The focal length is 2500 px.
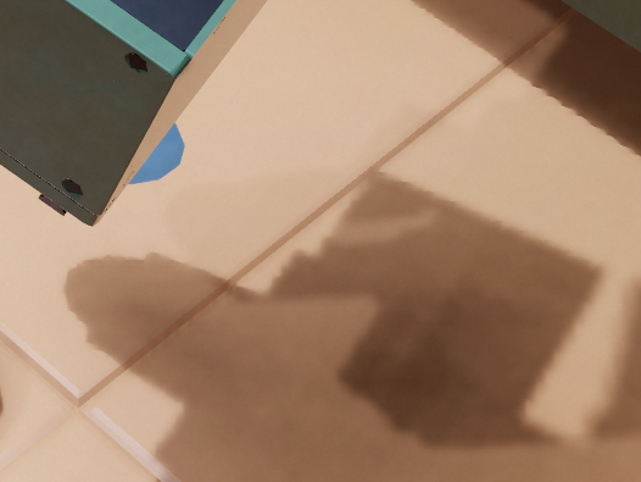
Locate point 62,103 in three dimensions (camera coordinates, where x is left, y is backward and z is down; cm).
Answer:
(5.4, -52.3, -2.9)

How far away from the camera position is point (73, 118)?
20.69 inches

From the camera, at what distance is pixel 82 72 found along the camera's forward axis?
1.677 ft

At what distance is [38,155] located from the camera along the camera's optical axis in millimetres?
543

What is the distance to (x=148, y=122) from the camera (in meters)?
0.512

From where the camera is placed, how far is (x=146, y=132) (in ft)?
1.692

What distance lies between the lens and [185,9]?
0.503 meters

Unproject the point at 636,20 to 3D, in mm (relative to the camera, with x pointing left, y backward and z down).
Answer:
(-91, -720, -63)

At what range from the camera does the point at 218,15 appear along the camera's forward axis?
50.5cm

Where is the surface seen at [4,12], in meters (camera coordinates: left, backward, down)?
(0.065, -0.509, -0.046)

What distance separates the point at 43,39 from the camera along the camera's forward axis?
0.509 metres

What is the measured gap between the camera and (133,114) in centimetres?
51.3
